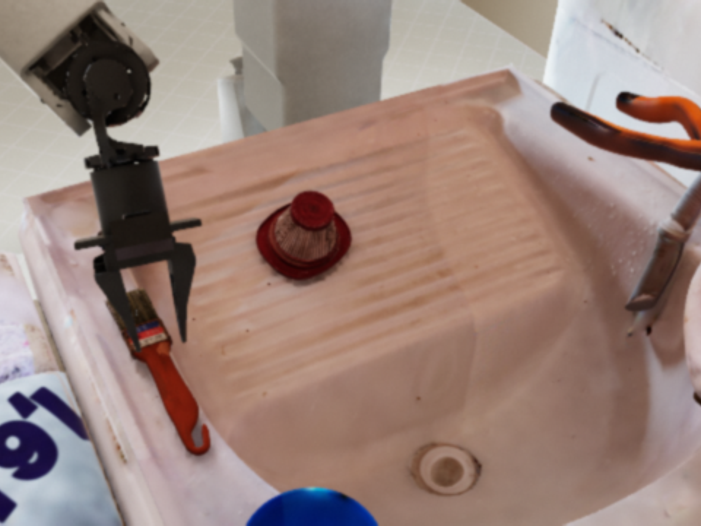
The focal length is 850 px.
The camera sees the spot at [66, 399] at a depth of 0.741 m.
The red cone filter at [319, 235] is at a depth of 0.909 m.
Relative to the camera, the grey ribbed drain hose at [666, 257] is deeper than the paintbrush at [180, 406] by 0.186 m.
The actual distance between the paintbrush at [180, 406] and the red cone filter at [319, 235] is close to 0.278 m.
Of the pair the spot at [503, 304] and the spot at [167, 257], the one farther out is the spot at [503, 304].
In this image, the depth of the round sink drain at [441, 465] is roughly 0.977 m.
